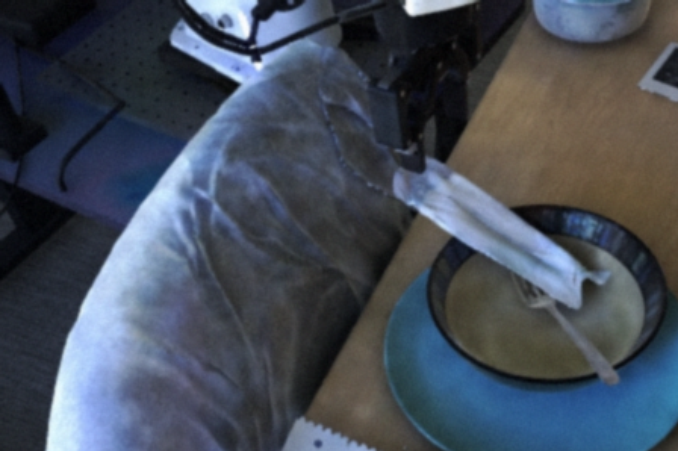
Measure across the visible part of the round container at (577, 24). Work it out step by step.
True size ≈ 12.5 cm
Edges: (538, 21), (643, 21)
Size in the image = 643 - 538 = 105 px
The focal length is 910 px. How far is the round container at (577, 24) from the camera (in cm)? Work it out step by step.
Depth = focal length · true size / size in the image = 910 · 12.5 / 105 = 108.3 cm
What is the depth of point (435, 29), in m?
0.660
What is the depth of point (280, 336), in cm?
77.8
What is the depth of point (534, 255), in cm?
82.3
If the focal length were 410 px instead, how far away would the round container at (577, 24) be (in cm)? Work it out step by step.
Depth = focal length · true size / size in the image = 410 · 12.5 / 105 = 48.8 cm
